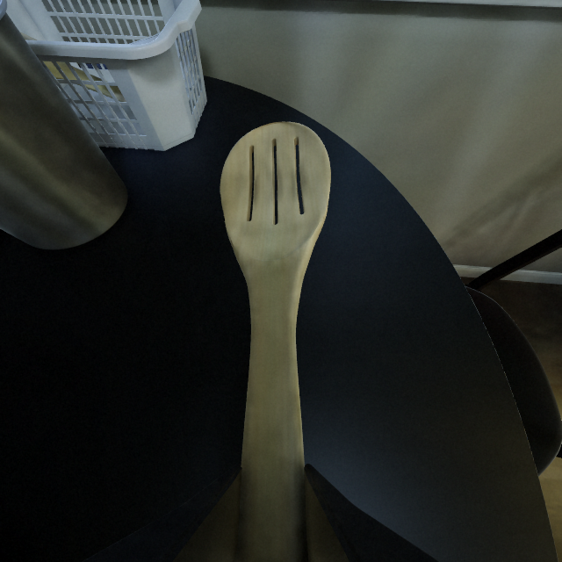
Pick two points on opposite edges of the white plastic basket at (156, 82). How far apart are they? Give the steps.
True size ≈ 19.1 cm
Opposite edges: (106, 14), (106, 147)
Apparent size = 147 − 14 = 133 px
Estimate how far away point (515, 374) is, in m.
0.470
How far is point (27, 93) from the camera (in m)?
0.168
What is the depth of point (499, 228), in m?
0.809
